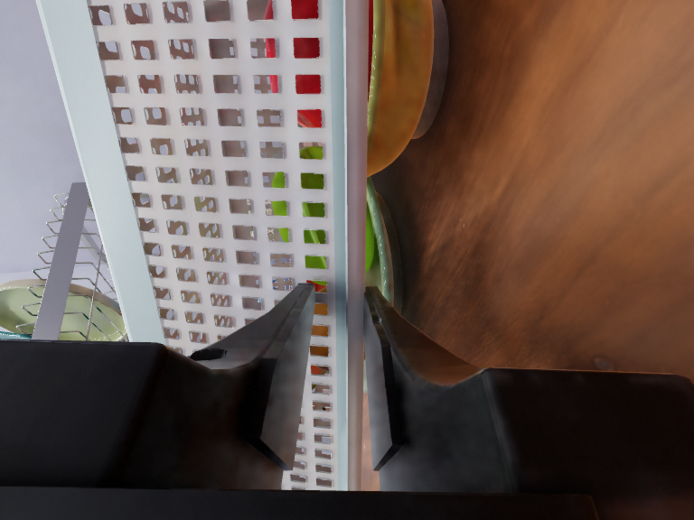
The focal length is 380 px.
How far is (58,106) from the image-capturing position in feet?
1.840

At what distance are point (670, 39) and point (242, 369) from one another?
0.107 metres

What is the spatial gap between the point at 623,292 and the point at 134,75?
6.50 inches

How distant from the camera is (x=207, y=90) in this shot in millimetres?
129

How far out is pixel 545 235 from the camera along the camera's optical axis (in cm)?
11.9

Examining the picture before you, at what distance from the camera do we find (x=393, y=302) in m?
0.245

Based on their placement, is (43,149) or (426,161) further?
(43,149)

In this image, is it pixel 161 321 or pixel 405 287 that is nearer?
pixel 161 321

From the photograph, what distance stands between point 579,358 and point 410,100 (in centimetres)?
11.0

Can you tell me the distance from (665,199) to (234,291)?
142 millimetres

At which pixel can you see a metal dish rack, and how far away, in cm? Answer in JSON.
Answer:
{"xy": [46, 323], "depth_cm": 48.1}

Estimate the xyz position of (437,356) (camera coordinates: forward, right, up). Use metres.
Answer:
(0.082, 0.020, -0.021)

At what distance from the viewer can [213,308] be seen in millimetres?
165

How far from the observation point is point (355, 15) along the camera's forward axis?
0.104 meters

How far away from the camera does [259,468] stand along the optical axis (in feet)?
0.270

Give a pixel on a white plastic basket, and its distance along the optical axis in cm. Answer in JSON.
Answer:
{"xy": [347, 106], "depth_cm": 11.1}

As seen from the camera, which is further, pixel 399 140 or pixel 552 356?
pixel 399 140

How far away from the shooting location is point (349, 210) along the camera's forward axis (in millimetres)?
124

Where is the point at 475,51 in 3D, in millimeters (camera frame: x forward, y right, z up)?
(144, 49, 79)
